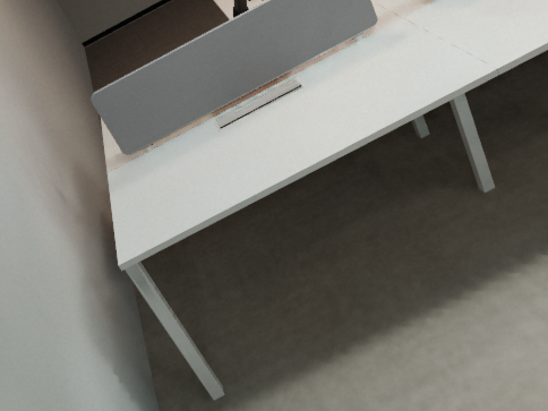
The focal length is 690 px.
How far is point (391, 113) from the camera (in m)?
2.296
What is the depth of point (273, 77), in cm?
286.7
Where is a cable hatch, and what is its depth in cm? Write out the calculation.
Pixel: (230, 116)
Edge pixels: (218, 123), (297, 81)
Size in pixels = √((297 - 218)² + (123 - 81)²) = 89 px
Actual size ≈ 36.7 cm
Distance = focal length · actual size / size in pixels = 690 · 36.7 / 89 = 284.5 cm
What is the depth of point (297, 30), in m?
2.799
